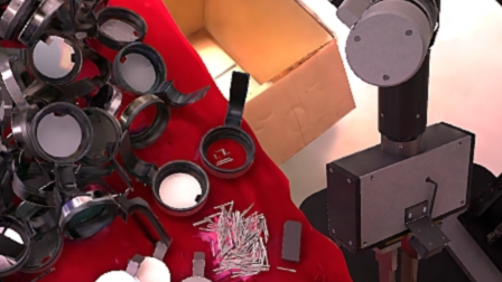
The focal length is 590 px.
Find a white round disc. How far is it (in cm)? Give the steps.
Pixel: (172, 197)
Edges: (122, 159), (206, 201)
Size in the image = sqrt((206 - 122)^2 + (201 - 159)^2) = 94 px
Actual size: about 11.6 cm
Depth = focal length * actual size / size in the image = 590 * 11.6 / 94 = 72.8 cm
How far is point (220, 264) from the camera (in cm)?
72.2
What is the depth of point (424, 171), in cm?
55.6
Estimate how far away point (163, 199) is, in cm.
75.8
